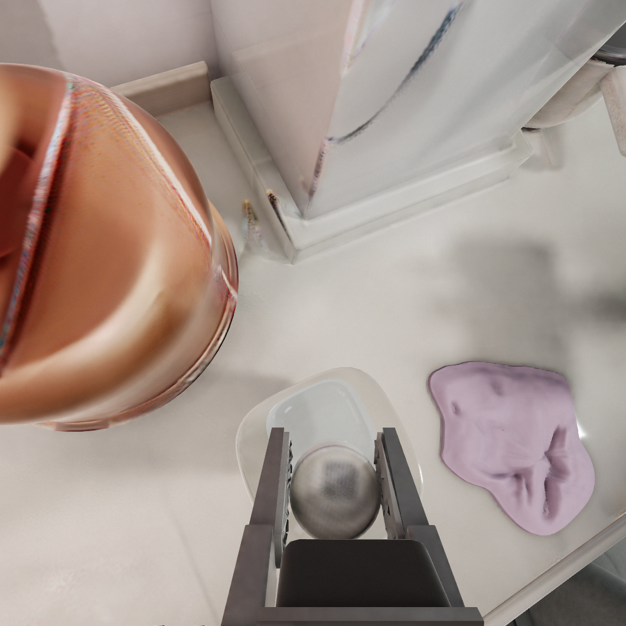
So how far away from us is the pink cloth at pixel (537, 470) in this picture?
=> 15.1 inches
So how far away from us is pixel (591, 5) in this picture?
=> 9.6 inches
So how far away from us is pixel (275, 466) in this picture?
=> 4.9 inches
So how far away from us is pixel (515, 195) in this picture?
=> 18.4 inches
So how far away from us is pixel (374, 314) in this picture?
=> 16.3 inches
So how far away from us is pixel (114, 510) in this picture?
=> 13.7 inches
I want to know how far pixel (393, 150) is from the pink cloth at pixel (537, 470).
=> 13.0 inches
